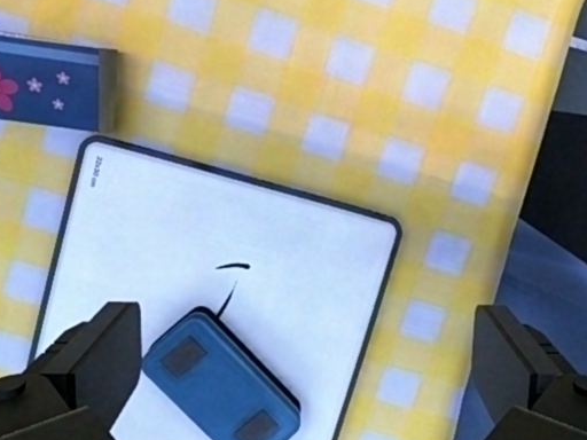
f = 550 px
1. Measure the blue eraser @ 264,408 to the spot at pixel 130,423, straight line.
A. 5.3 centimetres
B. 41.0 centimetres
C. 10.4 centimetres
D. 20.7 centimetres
C
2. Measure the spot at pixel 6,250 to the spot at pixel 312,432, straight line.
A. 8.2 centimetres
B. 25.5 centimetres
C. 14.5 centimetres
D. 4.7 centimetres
B
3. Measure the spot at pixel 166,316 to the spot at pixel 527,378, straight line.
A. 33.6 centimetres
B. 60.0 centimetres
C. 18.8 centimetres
A
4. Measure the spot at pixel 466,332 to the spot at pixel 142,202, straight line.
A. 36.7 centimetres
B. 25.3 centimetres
B
